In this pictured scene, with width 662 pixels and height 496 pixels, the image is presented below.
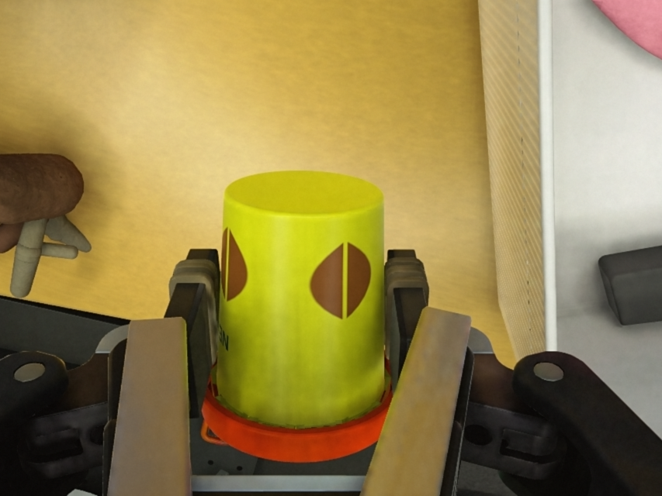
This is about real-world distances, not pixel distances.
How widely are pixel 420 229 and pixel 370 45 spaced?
0.119 meters

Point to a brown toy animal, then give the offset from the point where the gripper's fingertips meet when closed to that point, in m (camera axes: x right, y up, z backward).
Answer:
(42,201), offset (-0.149, 0.034, -0.192)

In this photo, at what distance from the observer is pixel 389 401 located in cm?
15.7

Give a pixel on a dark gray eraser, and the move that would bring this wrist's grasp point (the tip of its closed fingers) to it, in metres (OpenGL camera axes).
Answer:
(651, 287), offset (0.202, -0.016, -0.235)

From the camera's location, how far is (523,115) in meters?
0.271

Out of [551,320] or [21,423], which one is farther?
[551,320]

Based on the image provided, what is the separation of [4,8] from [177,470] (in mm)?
357

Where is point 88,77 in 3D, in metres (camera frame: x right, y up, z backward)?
(-0.139, 0.098, -0.384)

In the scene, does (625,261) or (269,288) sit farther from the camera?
(625,261)

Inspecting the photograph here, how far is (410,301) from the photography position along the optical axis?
0.144 meters

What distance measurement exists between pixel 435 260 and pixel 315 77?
142 mm

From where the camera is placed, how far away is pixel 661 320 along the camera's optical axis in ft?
1.373

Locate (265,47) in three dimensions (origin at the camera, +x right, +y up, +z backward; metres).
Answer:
(-0.037, 0.112, -0.374)

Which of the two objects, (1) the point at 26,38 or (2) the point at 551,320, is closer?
(2) the point at 551,320

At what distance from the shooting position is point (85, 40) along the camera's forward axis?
374 mm

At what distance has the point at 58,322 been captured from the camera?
0.528 m

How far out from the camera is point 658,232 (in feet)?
1.377

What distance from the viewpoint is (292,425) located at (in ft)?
0.489

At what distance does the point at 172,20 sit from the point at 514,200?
0.208 m
